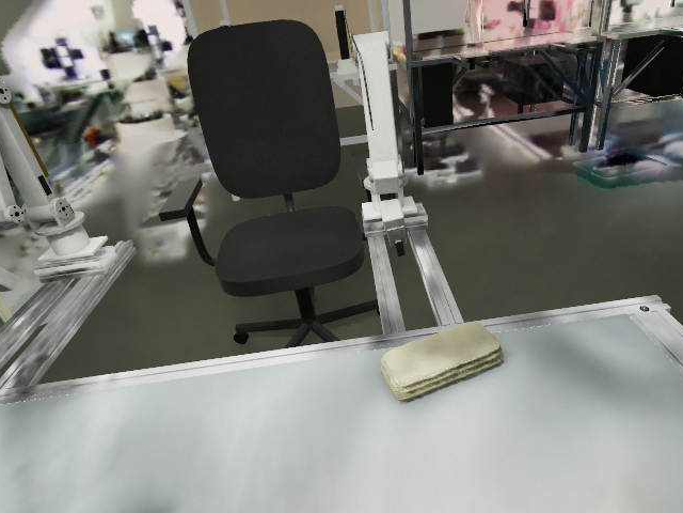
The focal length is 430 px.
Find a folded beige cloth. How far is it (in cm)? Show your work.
Pixel: (458, 356)
Endpoints: (385, 380), (495, 337)
Size in pixels = √((495 − 385)² + (380 − 337)²) = 118 px
Physical size ≈ 13.8 cm
Distance = focal length × physical size ÷ size in pixels = 430 × 13.8 ÷ 118 = 50.3 cm
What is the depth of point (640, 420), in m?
0.431
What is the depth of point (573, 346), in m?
0.525
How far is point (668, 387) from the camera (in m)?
0.460
